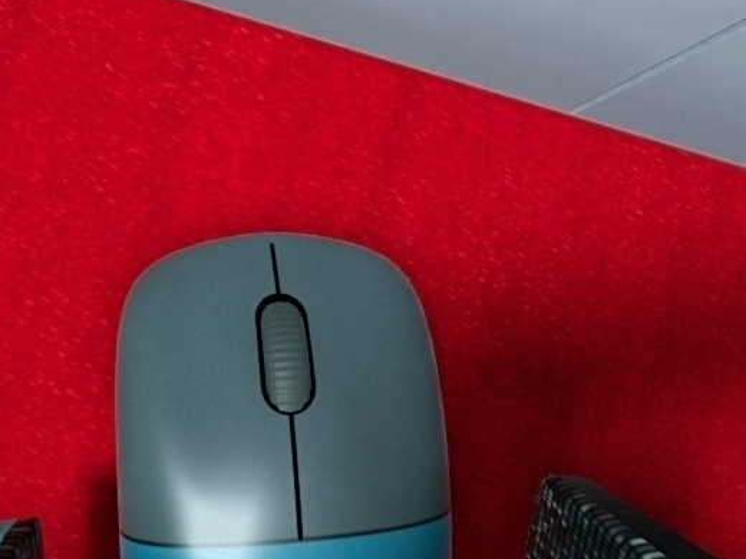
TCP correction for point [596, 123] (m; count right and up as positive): [0.076, 0.060]
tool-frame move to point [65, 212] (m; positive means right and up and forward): [-0.041, 0.045, 0.047]
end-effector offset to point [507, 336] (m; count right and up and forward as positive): [0.051, 0.017, 0.036]
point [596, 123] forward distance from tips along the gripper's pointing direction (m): 0.055
